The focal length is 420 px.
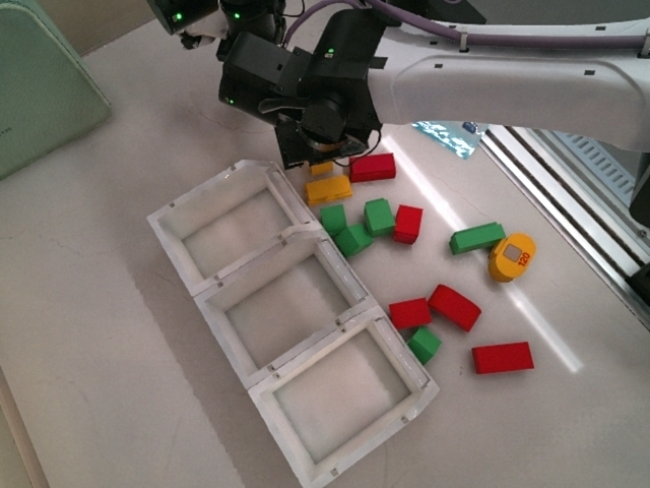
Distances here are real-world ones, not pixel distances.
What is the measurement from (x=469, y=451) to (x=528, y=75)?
1.405 ft

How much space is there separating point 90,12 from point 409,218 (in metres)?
0.644

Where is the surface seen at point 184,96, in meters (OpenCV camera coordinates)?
(-0.223, -0.235, 0.670)

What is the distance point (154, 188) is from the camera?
0.621 metres

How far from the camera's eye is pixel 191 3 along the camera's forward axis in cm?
41.6

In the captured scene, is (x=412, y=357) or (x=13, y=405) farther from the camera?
(x=13, y=405)

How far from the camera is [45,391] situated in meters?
0.538

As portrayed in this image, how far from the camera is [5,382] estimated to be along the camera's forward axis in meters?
0.547

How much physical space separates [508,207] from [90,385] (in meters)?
0.604

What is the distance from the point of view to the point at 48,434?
522mm

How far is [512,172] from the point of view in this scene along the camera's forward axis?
60.9 cm

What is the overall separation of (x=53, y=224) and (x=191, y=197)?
0.243 m

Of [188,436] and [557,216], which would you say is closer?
[188,436]

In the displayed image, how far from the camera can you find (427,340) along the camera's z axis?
517 millimetres

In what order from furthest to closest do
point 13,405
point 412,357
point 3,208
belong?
1. point 3,208
2. point 13,405
3. point 412,357

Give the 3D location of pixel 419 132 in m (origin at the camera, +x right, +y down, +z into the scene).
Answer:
(0.143, -0.167, 0.634)

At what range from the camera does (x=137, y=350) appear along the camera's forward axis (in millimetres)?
550
